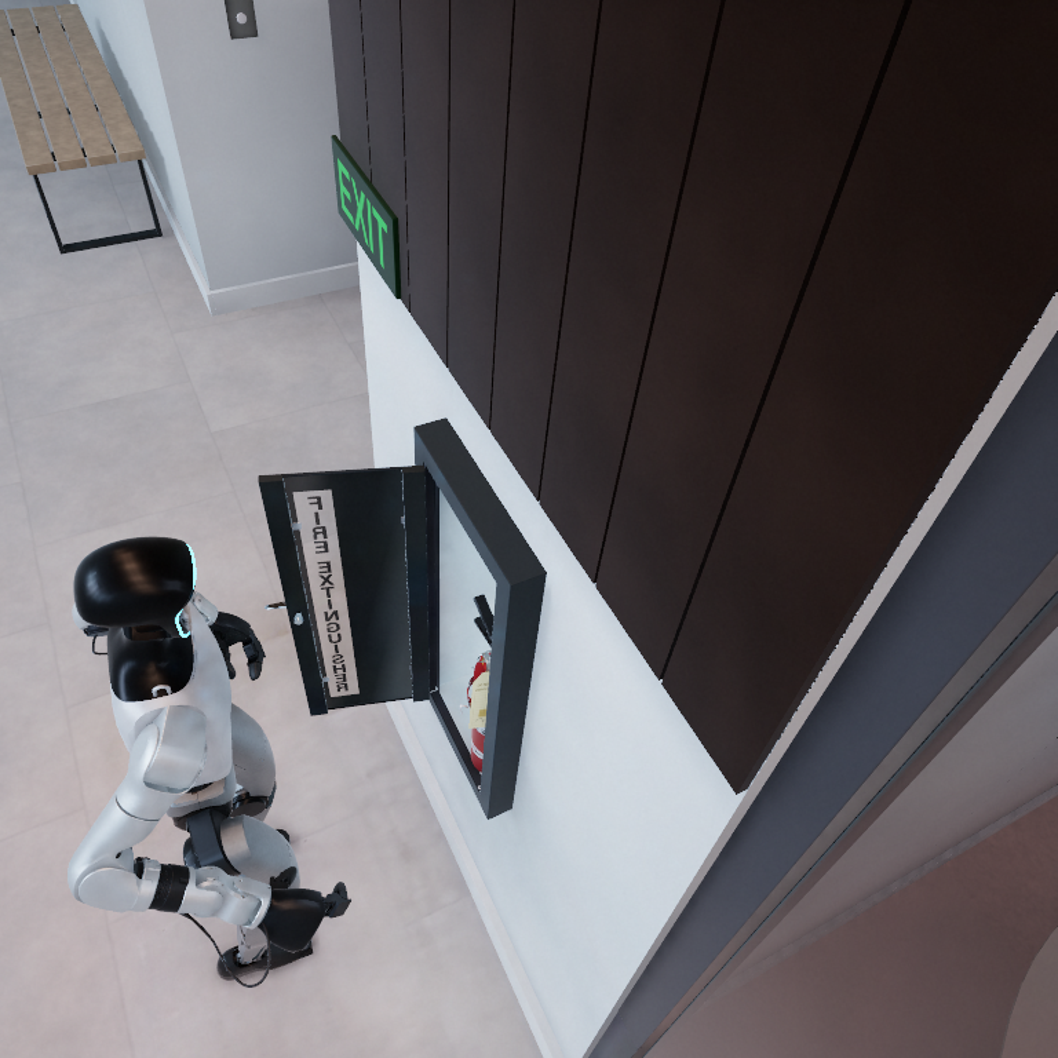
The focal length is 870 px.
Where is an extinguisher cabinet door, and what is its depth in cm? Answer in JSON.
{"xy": [374, 590], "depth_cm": 136.4}
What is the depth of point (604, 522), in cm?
82.2
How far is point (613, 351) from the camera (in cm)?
70.8
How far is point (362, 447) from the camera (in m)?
3.033
